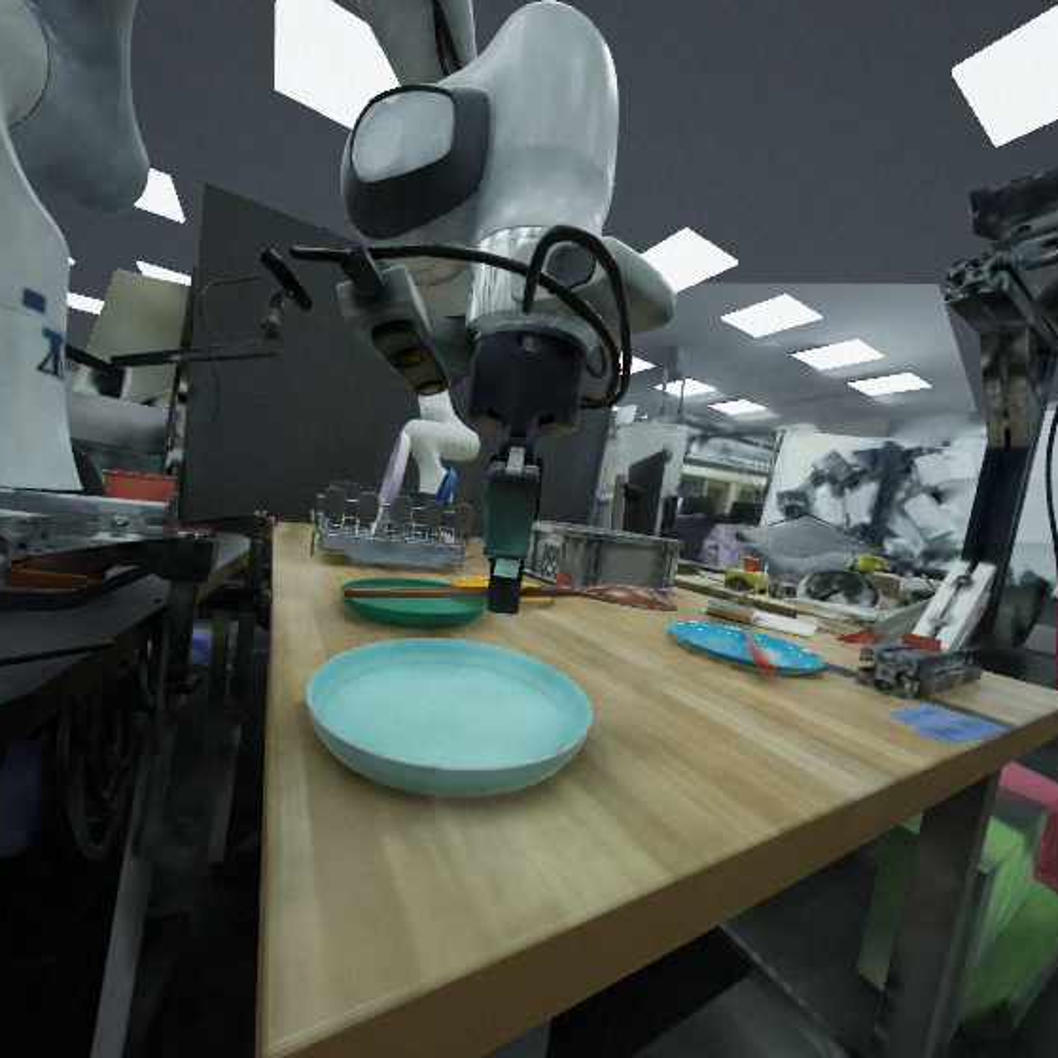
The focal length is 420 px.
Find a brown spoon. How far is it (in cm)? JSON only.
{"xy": [608, 591], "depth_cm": 28.3}
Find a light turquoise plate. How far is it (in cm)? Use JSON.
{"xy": [462, 727], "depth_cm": 27.1}
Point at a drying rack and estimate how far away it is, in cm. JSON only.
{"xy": [343, 506], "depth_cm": 76.9}
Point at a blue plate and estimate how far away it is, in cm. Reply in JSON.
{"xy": [722, 636], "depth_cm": 60.0}
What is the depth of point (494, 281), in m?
0.25
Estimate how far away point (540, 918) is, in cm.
15.3
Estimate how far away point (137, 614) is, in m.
0.29
